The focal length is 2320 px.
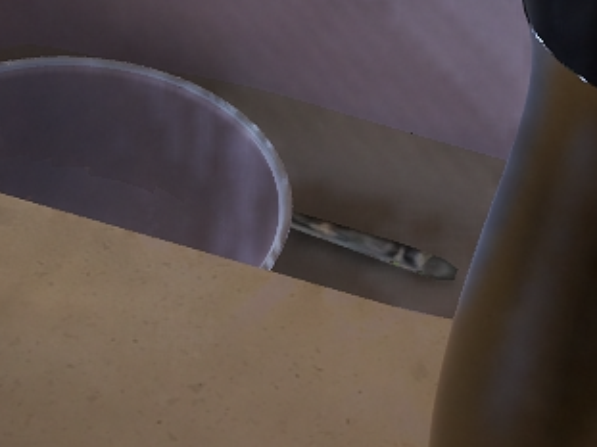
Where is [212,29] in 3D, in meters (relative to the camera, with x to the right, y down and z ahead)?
(-0.039, -0.087, 1.039)

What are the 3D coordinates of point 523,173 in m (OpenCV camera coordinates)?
(0.047, -0.010, 0.489)

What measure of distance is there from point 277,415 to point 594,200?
0.20 m

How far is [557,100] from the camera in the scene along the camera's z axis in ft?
1.53

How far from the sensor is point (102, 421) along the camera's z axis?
646 millimetres

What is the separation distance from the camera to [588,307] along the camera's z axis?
1.582 feet

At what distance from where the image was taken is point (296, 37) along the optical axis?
1.03 m

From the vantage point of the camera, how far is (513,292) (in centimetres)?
49.6

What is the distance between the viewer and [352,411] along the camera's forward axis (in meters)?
0.66

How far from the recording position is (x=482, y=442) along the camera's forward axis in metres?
0.52

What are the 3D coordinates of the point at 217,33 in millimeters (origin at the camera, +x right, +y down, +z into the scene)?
(-36, -85, 1039)

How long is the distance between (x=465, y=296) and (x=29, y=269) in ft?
0.67

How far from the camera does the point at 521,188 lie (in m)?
0.49

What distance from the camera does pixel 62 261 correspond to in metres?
0.69

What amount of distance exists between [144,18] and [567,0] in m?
0.56
